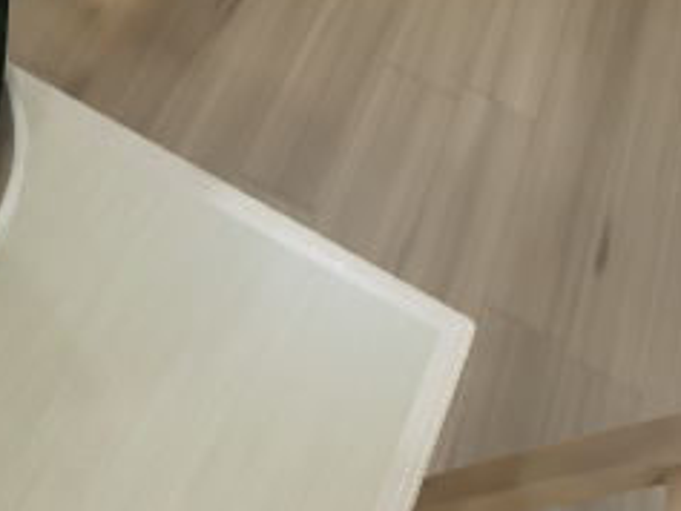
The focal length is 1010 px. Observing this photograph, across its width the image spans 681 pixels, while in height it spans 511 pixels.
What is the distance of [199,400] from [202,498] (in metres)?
0.059

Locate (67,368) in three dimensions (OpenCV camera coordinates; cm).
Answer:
(-16.5, 6.8, 62.3)

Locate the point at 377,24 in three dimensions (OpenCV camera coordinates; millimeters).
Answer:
(70, -426, 1828)

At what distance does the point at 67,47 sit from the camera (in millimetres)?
1593

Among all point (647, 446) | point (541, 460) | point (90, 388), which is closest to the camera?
point (90, 388)

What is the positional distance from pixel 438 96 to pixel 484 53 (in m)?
0.156

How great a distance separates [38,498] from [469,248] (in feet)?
3.881

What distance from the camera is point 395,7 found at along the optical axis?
1859 millimetres

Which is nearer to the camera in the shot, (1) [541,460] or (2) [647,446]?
(2) [647,446]

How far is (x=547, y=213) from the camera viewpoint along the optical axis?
5.842 feet

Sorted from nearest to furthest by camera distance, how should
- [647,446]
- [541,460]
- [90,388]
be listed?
1. [90,388]
2. [647,446]
3. [541,460]

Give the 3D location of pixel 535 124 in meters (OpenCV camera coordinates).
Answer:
(0.362, -0.243, 1.856)

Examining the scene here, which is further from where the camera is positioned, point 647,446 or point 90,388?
point 647,446

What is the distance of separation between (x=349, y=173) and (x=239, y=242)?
99.3 cm

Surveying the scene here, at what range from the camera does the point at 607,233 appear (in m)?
1.808

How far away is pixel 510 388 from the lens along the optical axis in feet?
5.300

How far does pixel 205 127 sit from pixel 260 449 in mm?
1043

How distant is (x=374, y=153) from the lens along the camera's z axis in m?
1.710

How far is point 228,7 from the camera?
1.731 m

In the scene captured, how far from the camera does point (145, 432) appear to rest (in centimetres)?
62.4

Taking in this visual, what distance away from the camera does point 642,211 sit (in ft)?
6.091

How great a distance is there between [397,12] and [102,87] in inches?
23.10
